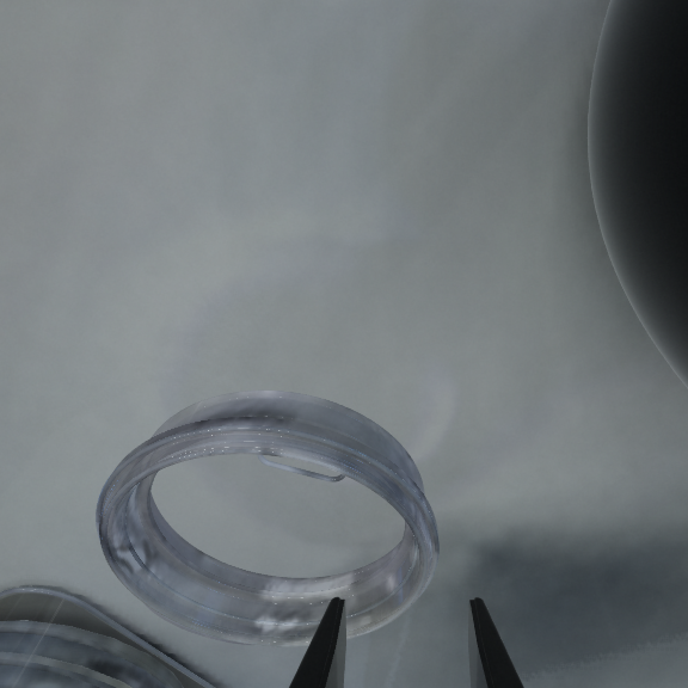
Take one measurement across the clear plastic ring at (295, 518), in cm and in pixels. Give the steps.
Actual size ≈ 7.5 cm
Edge pixels: (95, 518), (435, 518)
Size in pixels = 435 - 95 = 340 px
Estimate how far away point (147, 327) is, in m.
0.107
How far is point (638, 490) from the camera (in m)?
0.135
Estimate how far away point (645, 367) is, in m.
0.113
